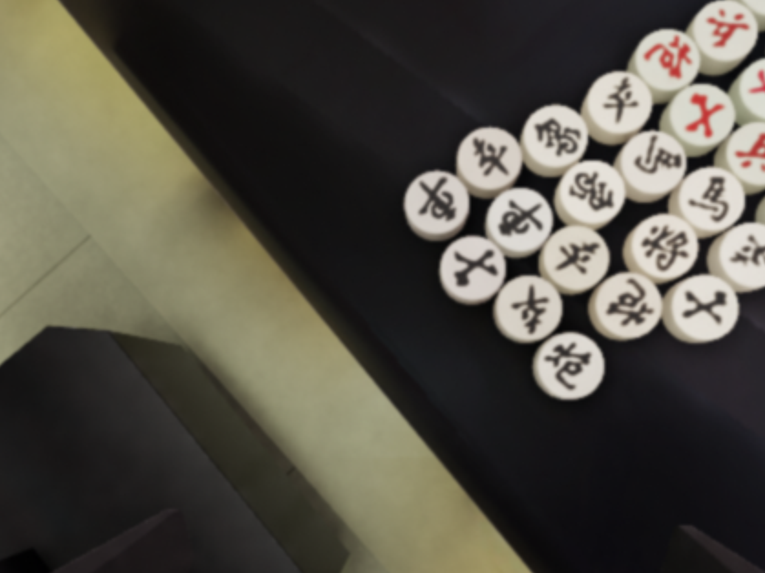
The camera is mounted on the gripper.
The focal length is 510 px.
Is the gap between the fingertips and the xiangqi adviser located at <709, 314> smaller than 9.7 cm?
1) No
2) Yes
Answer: 1
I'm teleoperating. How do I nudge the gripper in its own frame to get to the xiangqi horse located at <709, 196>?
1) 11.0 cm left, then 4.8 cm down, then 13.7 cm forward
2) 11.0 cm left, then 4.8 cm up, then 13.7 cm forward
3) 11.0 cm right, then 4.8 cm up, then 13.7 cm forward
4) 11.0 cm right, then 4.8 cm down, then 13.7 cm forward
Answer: 3
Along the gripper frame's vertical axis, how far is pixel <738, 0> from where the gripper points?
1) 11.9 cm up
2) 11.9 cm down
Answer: 1
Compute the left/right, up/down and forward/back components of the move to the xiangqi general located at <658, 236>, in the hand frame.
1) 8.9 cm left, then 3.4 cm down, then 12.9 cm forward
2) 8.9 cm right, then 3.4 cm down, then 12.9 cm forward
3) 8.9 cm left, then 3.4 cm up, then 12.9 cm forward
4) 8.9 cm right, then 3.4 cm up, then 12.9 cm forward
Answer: 4
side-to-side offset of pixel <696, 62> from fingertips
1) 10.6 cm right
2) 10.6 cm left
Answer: 1
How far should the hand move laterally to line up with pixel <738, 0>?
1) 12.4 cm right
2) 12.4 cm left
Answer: 1
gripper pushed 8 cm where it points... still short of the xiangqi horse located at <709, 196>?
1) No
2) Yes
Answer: 2
